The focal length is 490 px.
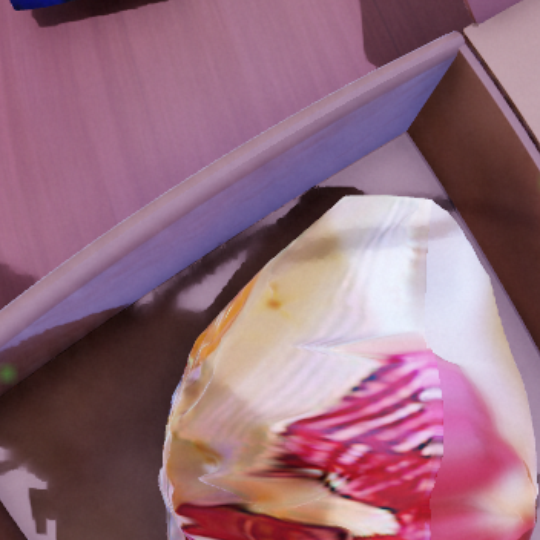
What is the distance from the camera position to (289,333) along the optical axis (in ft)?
0.320

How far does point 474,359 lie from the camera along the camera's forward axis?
3.75 inches

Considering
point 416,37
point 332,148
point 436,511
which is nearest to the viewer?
point 436,511

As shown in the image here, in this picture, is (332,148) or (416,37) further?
(416,37)

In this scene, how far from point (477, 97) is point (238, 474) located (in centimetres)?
9.2

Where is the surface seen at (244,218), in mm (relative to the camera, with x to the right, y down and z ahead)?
(-7, -14, 132)

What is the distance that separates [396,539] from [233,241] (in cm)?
9.5

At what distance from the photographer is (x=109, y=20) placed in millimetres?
156

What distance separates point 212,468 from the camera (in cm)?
10.0

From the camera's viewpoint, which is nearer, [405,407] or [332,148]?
[405,407]

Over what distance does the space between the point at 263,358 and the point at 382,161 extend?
0.251 feet

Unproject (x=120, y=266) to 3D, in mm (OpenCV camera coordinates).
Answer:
(-31, -1, 99)

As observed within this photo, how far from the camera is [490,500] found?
0.290 ft

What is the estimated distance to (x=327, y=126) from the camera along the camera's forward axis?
9.1cm

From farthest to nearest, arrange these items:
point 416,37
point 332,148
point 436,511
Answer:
point 416,37 → point 332,148 → point 436,511

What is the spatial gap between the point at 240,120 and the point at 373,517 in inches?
4.71

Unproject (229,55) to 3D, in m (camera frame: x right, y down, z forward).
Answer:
(-0.015, -0.070, 0.152)

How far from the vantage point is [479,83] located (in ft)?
0.289

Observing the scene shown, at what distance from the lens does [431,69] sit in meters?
0.091

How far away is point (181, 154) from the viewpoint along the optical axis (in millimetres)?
153

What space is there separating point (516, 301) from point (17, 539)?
19.3 centimetres

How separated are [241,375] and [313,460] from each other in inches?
0.90
